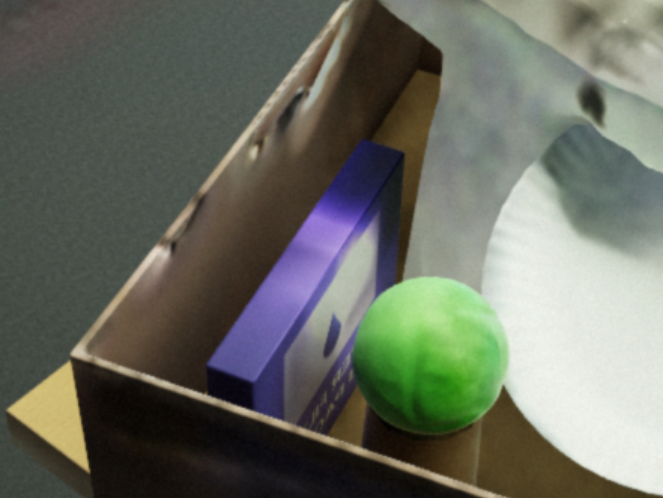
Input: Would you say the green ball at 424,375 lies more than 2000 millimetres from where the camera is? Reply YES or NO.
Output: NO
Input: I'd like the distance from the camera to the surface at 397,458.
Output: approximately 810 millimetres
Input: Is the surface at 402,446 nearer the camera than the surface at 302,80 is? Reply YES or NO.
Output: YES
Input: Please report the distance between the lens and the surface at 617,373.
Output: approximately 807 millimetres
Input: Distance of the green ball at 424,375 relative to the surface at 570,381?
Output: approximately 95 millimetres
